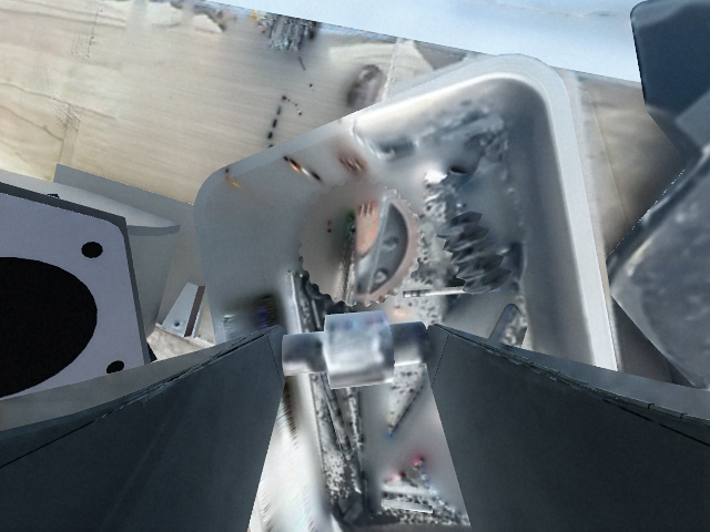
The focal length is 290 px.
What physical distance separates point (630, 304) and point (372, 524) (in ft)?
0.713

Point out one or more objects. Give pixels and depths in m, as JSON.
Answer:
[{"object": "thin silver rod", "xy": [459, 289], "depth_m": 0.185}, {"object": "dark metal rod", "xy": [344, 438], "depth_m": 0.203}, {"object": "silver metal fitting", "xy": [376, 345], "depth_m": 0.081}, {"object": "rusty gear", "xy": [365, 261], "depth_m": 0.191}, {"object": "black ribbed rubber boot", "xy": [468, 232], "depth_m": 0.163}]

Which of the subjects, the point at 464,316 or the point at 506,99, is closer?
the point at 506,99

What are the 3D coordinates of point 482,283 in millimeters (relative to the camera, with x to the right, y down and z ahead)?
(70, 9, 161)

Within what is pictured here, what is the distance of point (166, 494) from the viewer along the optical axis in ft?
0.119

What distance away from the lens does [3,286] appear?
0.343 ft

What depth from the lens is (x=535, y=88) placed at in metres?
0.138

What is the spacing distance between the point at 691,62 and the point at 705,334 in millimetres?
134

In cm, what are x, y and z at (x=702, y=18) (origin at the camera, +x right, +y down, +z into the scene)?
(16.9, -12.1, 14.2)

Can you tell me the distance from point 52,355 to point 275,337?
0.364 ft

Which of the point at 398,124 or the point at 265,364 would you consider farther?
the point at 398,124

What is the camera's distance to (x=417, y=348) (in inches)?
3.39

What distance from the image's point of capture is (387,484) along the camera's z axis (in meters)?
0.204

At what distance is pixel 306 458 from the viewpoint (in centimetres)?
21.7

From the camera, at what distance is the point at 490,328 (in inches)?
7.30

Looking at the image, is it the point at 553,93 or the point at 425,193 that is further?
the point at 425,193

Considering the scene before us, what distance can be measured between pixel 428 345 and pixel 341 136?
12.4 centimetres

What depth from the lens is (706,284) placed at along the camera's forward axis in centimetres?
14.2
